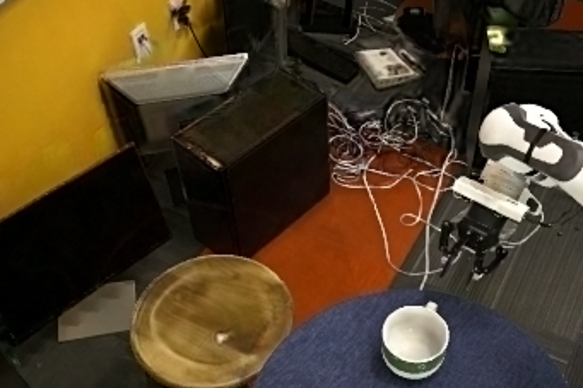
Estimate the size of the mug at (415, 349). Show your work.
Physical span: about 13.3 cm
Edges: (409, 306), (420, 377)
Span in pixels = sqrt((420 - 409)^2 + (377 - 306)^2) = 72 px
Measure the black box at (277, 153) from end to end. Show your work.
Physical span: about 52.5 cm
Edges: (188, 212), (328, 121)
Span in pixels = sqrt((328 - 188)^2 + (212 - 121)^2) = 167 px
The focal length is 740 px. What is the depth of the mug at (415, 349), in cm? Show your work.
Distance = focal length * physical span / span in pixels = 740 * 13.3 / 72 = 136.7 cm
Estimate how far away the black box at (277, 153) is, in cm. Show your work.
Distance = focal length * physical span / span in pixels = 740 * 52.5 / 167 = 232.6 cm
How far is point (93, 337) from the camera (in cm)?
223.3
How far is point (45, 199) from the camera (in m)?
1.914
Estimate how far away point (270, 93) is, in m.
2.268
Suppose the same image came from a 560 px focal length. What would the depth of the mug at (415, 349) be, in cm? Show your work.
Distance = focal length * physical span / span in pixels = 560 * 13.3 / 72 = 103.4 cm
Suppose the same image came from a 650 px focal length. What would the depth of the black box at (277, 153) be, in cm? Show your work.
Distance = focal length * physical span / span in pixels = 650 * 52.5 / 167 = 204.3 cm
